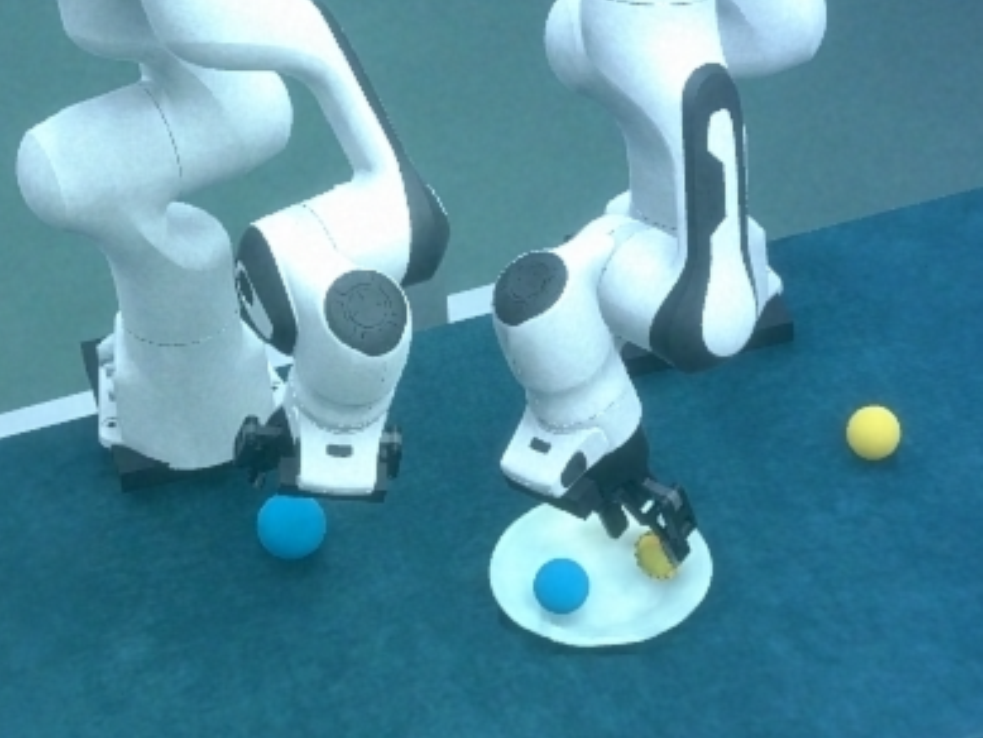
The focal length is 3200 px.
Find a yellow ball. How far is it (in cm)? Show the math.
Location: (875, 433)
Edge pixels: (846, 433), (899, 433)
Size in pixels = 899 - 846 = 53 px
True size: about 4.8 cm
Distance from the camera = focal length * true size / size in pixels = 3200 * 4.8 / 53 = 289.8 cm
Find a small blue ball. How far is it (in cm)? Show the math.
Location: (564, 585)
Edge pixels: (533, 586), (588, 586)
Size in pixels = 588 - 533 = 55 px
True size: about 4.9 cm
Distance from the camera = focal length * true size / size in pixels = 3200 * 4.9 / 55 = 285.1 cm
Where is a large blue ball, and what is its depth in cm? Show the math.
Location: (304, 534)
Edge pixels: (258, 526), (325, 526)
Size in pixels = 325 - 258 = 67 px
True size: about 6.1 cm
Distance from the camera = focal length * true size / size in pixels = 3200 * 6.1 / 67 = 291.3 cm
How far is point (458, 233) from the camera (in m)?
4.452
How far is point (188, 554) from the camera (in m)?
2.960
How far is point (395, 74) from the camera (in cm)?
475.5
